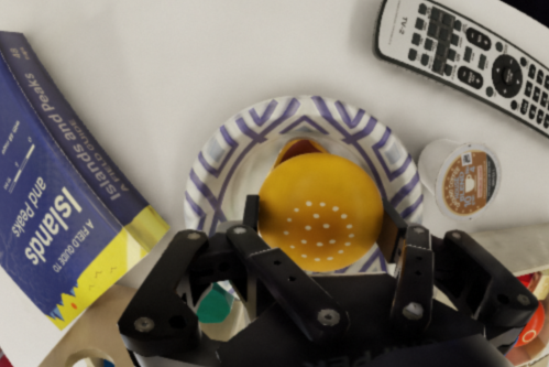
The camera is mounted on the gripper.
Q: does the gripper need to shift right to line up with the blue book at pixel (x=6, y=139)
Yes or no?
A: no
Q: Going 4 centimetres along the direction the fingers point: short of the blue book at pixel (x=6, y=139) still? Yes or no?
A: no
